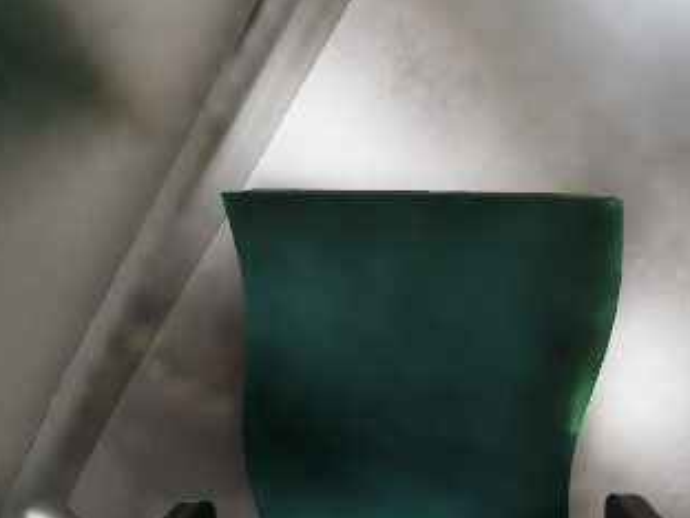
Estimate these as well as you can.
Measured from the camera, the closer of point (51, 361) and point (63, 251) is point (63, 251).
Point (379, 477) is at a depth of 9.1 cm.
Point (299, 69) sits 8.5 cm from the camera.
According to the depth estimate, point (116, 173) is 7.6 cm from the camera.
